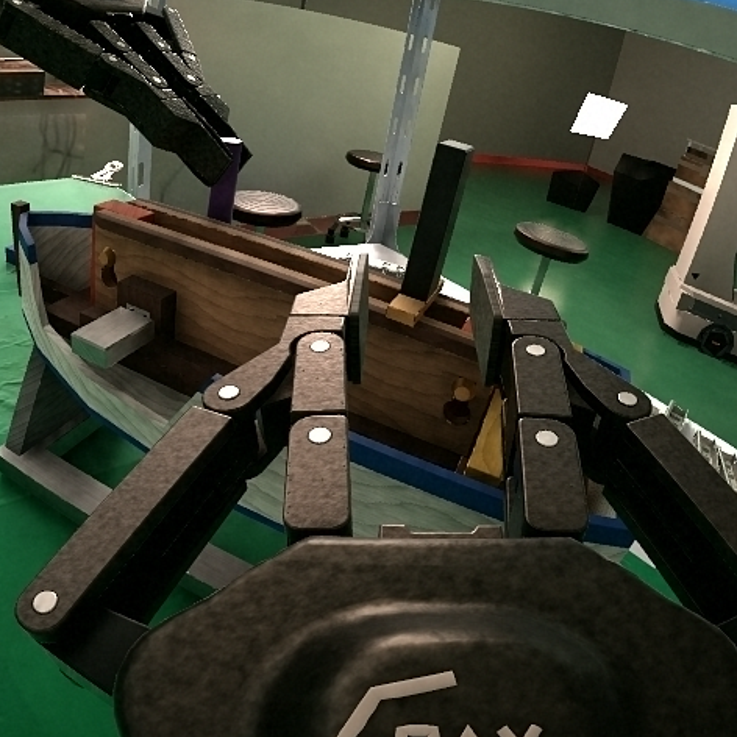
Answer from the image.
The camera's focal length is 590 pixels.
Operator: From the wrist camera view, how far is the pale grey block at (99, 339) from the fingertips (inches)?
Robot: about 4.7 in
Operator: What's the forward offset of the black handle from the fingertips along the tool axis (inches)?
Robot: about 1.0 in
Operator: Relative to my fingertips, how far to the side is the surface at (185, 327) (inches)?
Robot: left 3.6 in
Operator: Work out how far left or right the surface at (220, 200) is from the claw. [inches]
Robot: left 3.3 in
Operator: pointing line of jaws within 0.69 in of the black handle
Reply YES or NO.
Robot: YES
